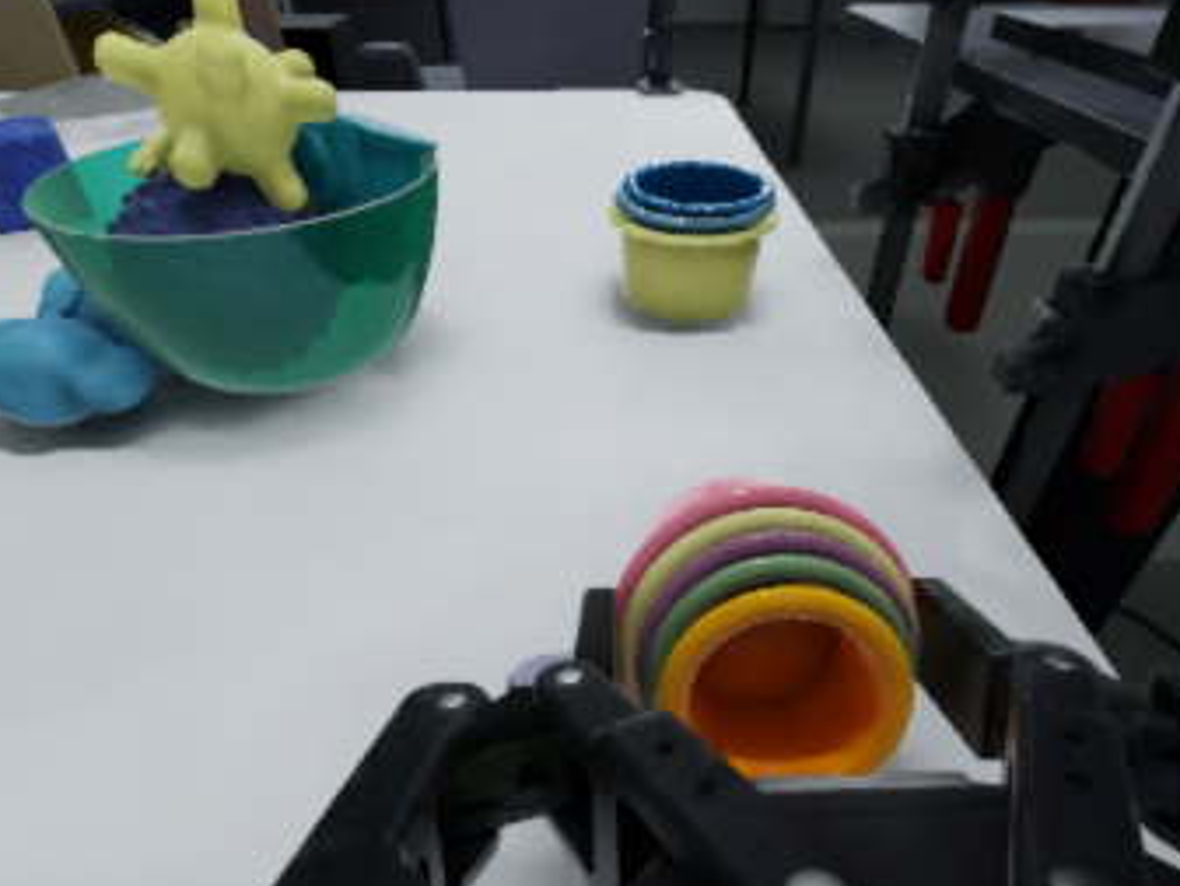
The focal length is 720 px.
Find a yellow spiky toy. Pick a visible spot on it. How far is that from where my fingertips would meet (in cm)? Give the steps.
Where the fingertips would meet: at (754, 610), depth ≈ 17.0 cm
Yellow spiky toy: at (250, 103), depth ≈ 25.0 cm
Forward = object depth - fingertip depth = 25.0 - 17.0 = 8.0 cm
Right of the fingertips ≈ -16.0 cm
Down from the fingertips ≈ -16.2 cm
Distance = √(forward² + right² + down²) = √(8.0² + (-16.0)² + (-16.2)²) = 24.1 cm
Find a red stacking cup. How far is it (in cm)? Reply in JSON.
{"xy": [677, 523], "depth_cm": 15.3}
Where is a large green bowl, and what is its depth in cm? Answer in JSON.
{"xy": [201, 327], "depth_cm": 25.6}
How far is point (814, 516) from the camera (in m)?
0.147
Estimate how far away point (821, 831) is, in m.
0.085
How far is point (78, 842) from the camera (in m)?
0.167
